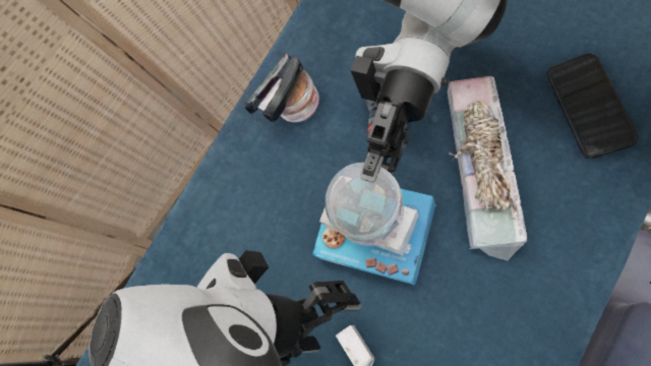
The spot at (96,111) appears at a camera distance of 127.2 cm.
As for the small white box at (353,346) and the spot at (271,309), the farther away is the small white box at (353,346).
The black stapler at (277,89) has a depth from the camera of 84.0 cm.
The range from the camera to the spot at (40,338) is 138.9 cm.
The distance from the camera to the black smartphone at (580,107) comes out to 77.4 cm.
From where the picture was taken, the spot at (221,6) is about 139.0 cm away.
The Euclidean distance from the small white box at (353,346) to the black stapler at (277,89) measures 44.2 cm.
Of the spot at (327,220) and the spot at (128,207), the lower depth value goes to the spot at (327,220).
